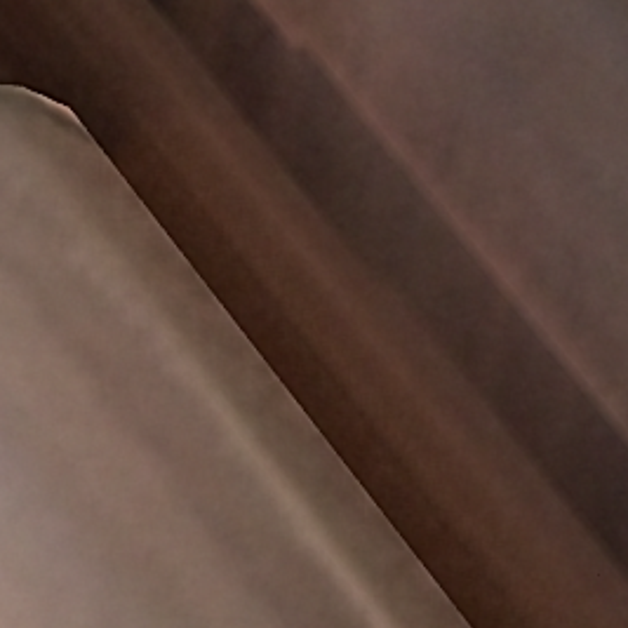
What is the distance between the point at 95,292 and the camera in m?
0.299

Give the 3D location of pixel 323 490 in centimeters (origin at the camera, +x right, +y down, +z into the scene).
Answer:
(0.1, 1.7, 29.6)

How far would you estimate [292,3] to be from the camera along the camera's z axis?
32.5cm

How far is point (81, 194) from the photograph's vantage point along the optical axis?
31.1 cm

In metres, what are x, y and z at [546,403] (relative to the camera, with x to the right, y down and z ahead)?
(0.023, 0.009, 0.304)

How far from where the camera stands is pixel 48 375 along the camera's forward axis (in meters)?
0.289

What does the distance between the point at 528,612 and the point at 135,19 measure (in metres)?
0.080

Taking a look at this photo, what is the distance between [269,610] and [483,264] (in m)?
0.049

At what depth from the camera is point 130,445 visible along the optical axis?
28.6 cm

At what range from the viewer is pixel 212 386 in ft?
0.978

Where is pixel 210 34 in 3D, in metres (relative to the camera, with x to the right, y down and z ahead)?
(-0.011, -0.030, 0.329)

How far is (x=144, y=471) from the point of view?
0.285m

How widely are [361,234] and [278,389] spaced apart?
20 mm

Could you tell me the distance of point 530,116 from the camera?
313 millimetres

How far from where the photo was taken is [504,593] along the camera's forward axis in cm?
30.9
